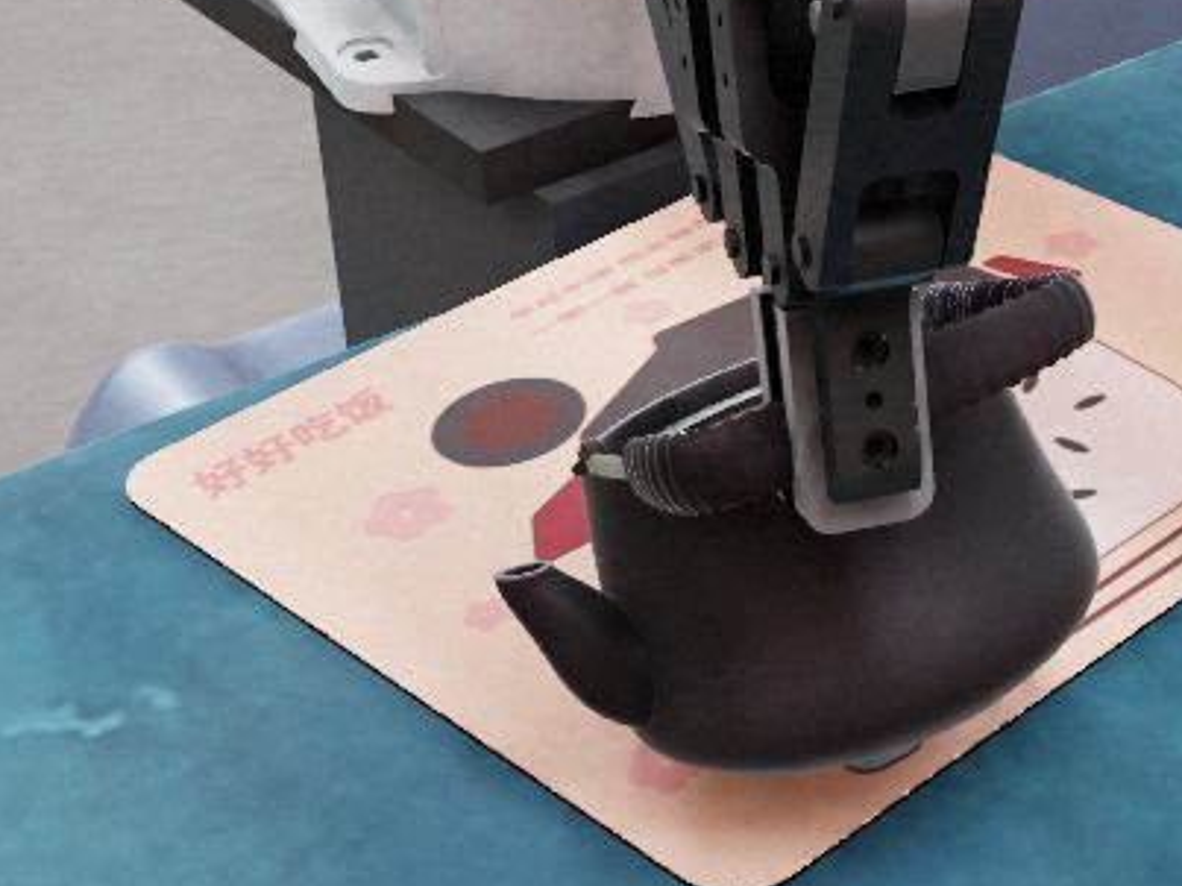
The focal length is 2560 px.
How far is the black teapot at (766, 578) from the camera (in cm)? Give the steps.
Real size ≈ 9.8 cm
Endpoints: (551, 666), (1049, 463)
Apparent size = √((1049 - 551)² + (666 - 463)²) = 538 px
Distance from the camera = focal length · real size / apparent size = 2560 · 9.8 / 538 = 46.6 cm
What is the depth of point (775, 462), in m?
0.407
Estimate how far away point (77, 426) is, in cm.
129.4
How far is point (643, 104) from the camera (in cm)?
72.4
